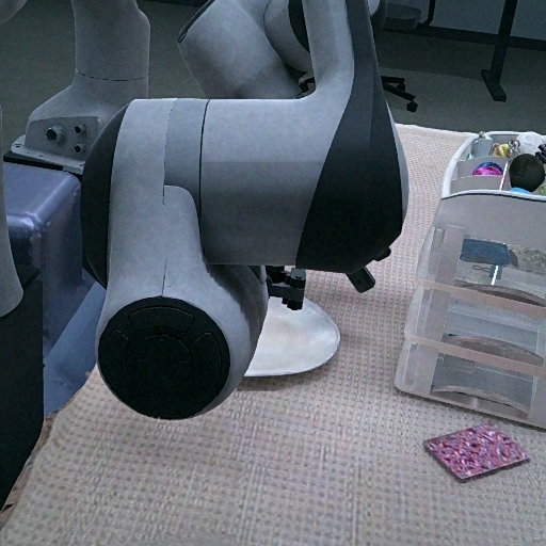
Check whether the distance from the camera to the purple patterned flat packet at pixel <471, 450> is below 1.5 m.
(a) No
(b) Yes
(b) Yes
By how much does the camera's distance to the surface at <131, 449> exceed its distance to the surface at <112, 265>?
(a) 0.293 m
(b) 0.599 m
(a) 0.293 m
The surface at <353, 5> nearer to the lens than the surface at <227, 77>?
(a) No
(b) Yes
(b) Yes
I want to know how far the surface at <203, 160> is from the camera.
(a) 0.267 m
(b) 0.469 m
(b) 0.469 m
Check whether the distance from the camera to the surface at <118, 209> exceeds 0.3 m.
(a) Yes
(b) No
(a) Yes
